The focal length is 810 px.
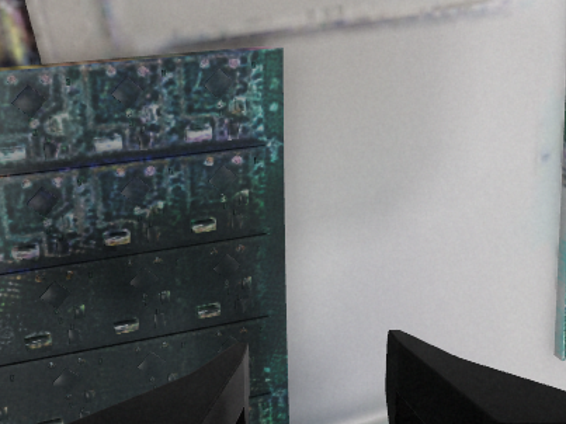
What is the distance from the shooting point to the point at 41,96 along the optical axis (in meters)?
0.173

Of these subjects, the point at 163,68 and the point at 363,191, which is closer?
the point at 163,68

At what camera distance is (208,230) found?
0.644 ft

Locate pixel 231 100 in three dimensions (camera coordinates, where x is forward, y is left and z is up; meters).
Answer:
(0.186, 0.012, 0.026)

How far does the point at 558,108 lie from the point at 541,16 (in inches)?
1.10

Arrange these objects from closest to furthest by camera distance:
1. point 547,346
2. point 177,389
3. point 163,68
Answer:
point 177,389
point 163,68
point 547,346

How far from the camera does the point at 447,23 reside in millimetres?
206

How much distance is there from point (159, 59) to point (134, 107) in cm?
1.2

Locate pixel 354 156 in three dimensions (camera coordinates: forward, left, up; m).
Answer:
(0.210, -0.019, 0.014)

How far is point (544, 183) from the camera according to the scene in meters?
0.236

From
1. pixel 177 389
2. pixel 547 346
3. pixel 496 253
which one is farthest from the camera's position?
pixel 547 346

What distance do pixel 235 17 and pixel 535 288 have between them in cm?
12.9

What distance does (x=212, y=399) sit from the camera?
0.115 m

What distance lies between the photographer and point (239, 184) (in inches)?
7.70

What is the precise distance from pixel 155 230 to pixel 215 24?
0.165 ft

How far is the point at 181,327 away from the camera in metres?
0.206

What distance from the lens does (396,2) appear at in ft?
0.653

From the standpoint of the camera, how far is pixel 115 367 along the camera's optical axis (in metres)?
0.203

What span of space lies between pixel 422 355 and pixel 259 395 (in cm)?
9.5

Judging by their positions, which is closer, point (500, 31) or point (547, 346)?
point (500, 31)

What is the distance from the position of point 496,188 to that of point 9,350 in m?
0.136

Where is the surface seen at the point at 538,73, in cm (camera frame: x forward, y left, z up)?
(22.2, -7.0, 3.8)
